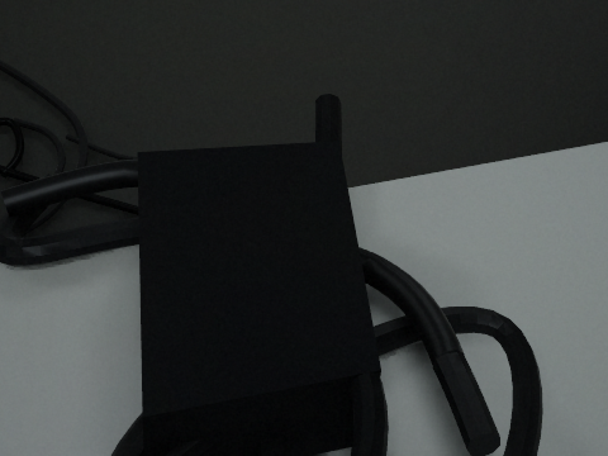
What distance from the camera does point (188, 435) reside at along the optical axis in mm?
338

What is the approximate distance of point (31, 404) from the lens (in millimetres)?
366

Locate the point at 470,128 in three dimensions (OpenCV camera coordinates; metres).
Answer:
(0.187, -0.112, 1.659)

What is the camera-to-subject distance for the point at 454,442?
0.364 meters

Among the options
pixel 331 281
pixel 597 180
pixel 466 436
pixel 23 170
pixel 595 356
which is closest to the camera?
pixel 466 436

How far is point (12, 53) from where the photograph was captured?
170.6 centimetres

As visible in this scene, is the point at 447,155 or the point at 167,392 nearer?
the point at 167,392

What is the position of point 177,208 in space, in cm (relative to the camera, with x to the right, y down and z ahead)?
(-3.2, -0.5, 37.9)

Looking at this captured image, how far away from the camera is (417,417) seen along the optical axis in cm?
36.9

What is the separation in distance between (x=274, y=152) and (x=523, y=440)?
0.333 feet

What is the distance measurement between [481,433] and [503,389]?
0.055 m

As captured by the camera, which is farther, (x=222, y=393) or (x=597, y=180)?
(x=597, y=180)

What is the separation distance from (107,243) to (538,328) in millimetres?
118

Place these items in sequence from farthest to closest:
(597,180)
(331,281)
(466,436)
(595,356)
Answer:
(597,180) → (595,356) → (331,281) → (466,436)

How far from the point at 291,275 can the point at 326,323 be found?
18 mm

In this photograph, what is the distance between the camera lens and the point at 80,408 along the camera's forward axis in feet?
1.200

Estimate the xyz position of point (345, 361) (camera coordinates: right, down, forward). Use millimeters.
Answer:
(10, 31, 344)

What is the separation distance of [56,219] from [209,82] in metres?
0.278

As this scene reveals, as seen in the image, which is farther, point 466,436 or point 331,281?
point 331,281

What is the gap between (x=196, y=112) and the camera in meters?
1.650

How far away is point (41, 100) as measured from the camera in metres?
1.648

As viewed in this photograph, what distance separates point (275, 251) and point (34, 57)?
1383 millimetres

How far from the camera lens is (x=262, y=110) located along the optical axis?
1.659m
